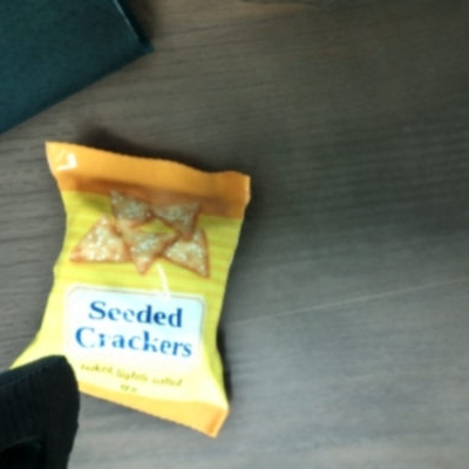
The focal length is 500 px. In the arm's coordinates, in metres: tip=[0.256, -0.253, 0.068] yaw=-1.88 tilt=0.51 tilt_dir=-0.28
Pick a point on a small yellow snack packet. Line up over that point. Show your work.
Small yellow snack packet: at (128, 229)
Spot straight below the gripper: (303, 342)
Error right in the image ≈ -0.051 m
Error up in the image ≈ 0.035 m
Image right, in the arm's axes = (cos(yaw), sin(yaw)) = (cos(-1.88), sin(-1.88)) = (-0.304, -0.953)
Image up, in the arm's axes = (-sin(yaw), cos(yaw)) = (0.953, -0.304)
Move = error right × image right + error up × image up = -0.051 × (-0.304, -0.953) + 0.035 × (0.953, -0.304) = (0.049, 0.038) m
Target = tip + move = (0.256, -0.253) + (0.049, 0.038) = (0.305, -0.215) m
Distance to move = √(0.049² + 0.038²) = 0.062 m
Lined up to begin with (within 0.02 m)? 0.062 ≥ 0.02, so no
